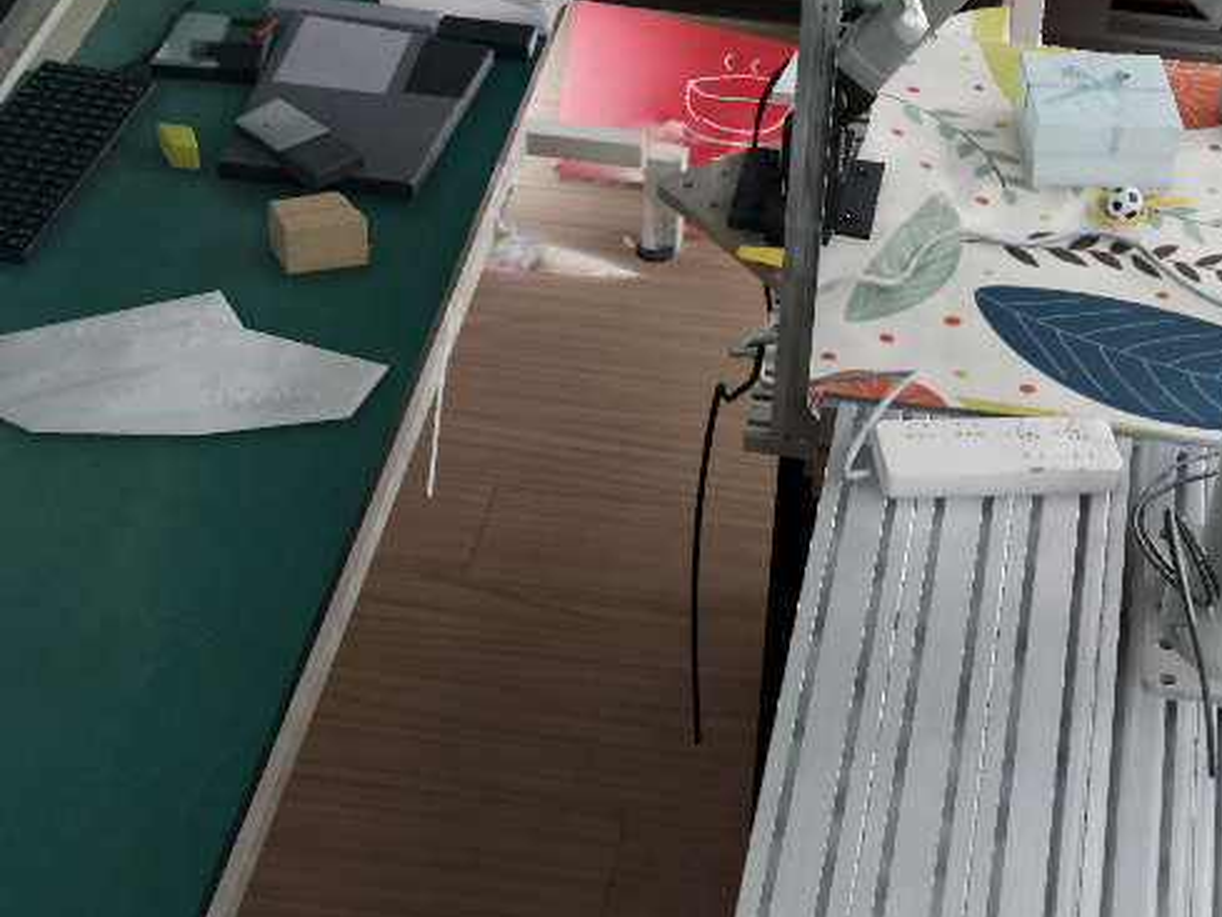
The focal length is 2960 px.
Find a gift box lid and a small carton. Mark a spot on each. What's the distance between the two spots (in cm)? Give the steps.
Gift box lid: at (1098, 91), depth ~ 302.6 cm
Small carton: at (296, 223), depth ~ 275.8 cm
Difference across the image ~ 79.2 cm
Depth difference = 302.6 - 275.8 = 26.8 cm
Straight-line distance = sqrt(difference across the image**2 + depth difference**2) = sqrt(79.2**2 + 26.8**2) = 83.6 cm
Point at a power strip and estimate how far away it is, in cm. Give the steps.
Position in the image: (905, 460)
Edge pixels: (874, 459), (1118, 453)
Size in the image = sqrt((1118 - 874)**2 + (459 - 453)**2) = 244 px
True size ~ 20.7 cm
Depth = focal length * true size / size in the image = 2960 * 20.7 / 244 = 251.1 cm
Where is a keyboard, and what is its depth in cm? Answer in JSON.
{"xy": [41, 118], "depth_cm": 294.0}
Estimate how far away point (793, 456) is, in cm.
265.3
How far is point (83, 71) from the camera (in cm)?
301.4
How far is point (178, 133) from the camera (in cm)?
291.7
